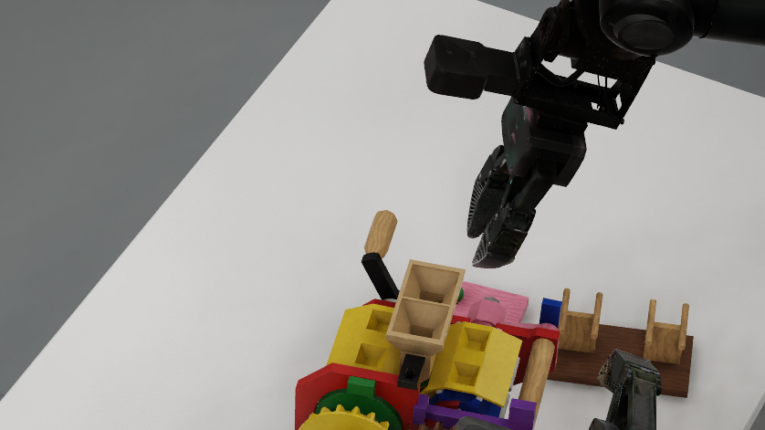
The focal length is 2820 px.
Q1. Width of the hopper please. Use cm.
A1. Probably around 5 centimetres.

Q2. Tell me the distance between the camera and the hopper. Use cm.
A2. 226 centimetres, roughly.

